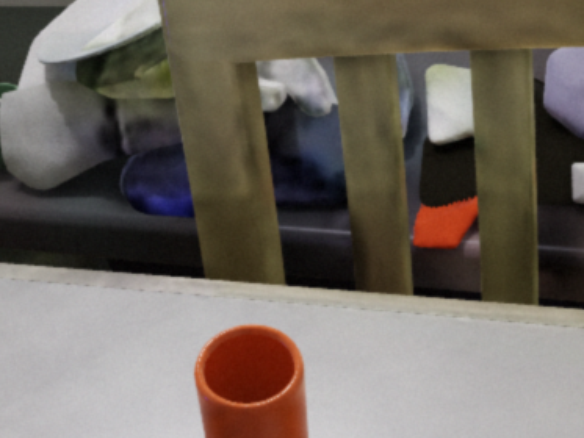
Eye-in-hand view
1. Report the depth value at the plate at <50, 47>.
109.0 cm
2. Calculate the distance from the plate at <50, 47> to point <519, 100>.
69.5 cm
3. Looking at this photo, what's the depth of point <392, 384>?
39.5 cm
